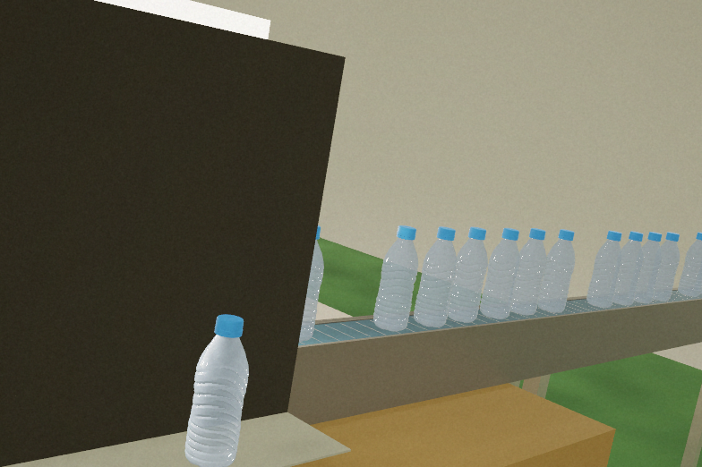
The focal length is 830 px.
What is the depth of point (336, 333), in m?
1.406
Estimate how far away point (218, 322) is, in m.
0.983
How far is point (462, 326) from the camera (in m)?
1.605
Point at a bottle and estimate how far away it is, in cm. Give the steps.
Pixel: (497, 299)
Opposite edges: (493, 318), (511, 228)
Span in the image = sqrt((511 - 493)**2 + (318 - 228)**2) = 92 px
Real span ~ 18.8 cm
Distance = focal length * real span / span in the image = 830 * 18.8 / 92 = 169.6 cm
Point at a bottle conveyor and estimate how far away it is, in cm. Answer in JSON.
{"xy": [324, 339], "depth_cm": 135.8}
